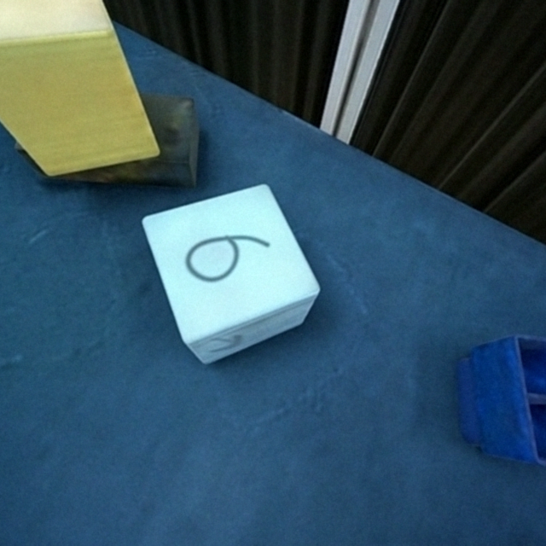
- the white cube at x=225, y=265 aperture needed (cm): 6.9
- 3D dist the white cube at x=225, y=265 to the blue square container at x=544, y=415 (cm): 19.6
- the blue square container vs the yellow cube at x=44, y=51 nearer camera: yellow cube
- the white cube at x=225, y=265 distance from viewpoint (cm): 16.3
